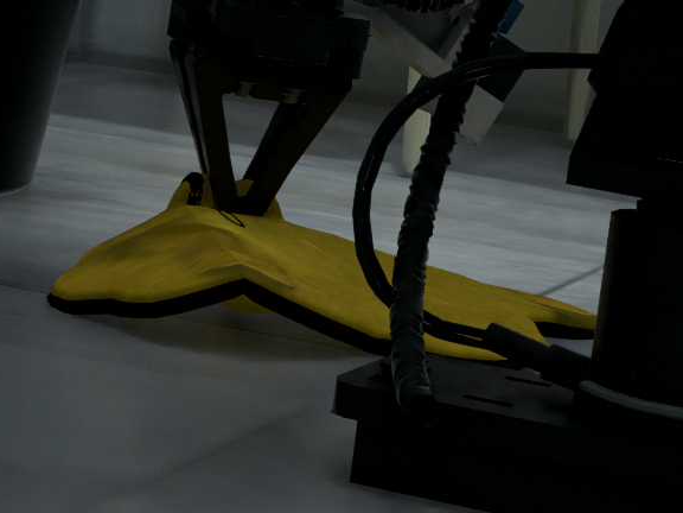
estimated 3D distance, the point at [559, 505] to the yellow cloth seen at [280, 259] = 27.1 centimeters
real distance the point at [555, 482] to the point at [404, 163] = 88.9 centimeters
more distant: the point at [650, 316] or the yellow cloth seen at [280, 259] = the yellow cloth seen at [280, 259]
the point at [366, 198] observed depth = 68.7 centimeters
